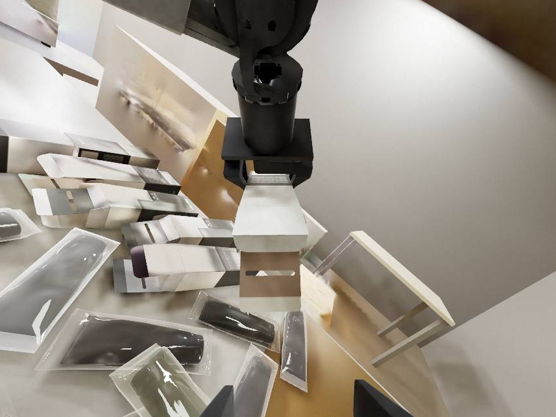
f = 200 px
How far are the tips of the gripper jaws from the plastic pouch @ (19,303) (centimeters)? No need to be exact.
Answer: The plastic pouch @ (19,303) is 29 centimeters away.
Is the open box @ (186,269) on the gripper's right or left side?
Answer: That's left.
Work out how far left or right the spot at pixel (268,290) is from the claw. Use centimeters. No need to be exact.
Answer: It comes to 1 centimeter to the left.
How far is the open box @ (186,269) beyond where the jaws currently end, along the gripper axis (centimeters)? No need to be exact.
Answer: 24 centimeters ahead.
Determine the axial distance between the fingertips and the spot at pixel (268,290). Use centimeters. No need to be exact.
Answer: Close to 13 centimeters.
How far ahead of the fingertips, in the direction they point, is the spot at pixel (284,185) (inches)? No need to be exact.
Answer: That'd be 8 inches.
